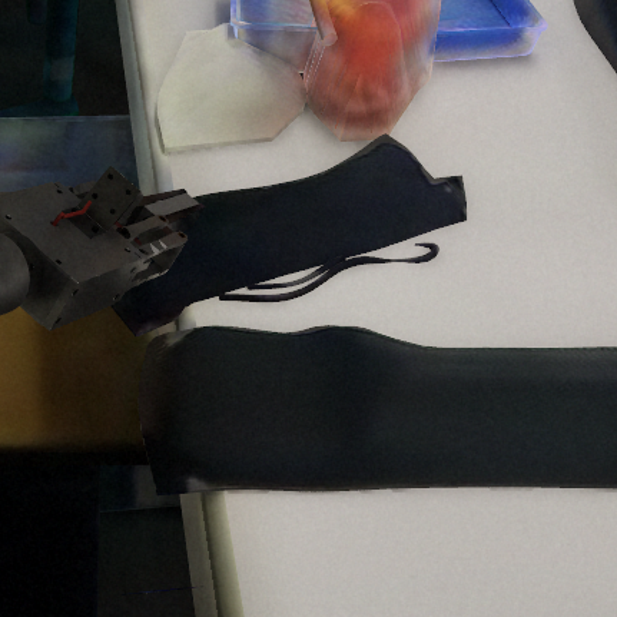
Is the off-white flat polygon at pixel <205, 106> less than 1.9 ft from the camera? (Y/N)
N

Please give distance of the surface at <53, 531> from the off-white flat polygon at pixel <205, 106>.
~1.6 ft

Can you tell how far the surface at <53, 531> is from the camera?
~4.6 ft

How far does the red plastic bag at pixel <365, 88> sit from the surface at <401, 281>?
~0.7 ft

whats closer to the camera the surface at <272, 105> or the surface at <401, 281>
the surface at <401, 281>

Find the depth of the red plastic bag at pixel <365, 88>.
~4.1 ft

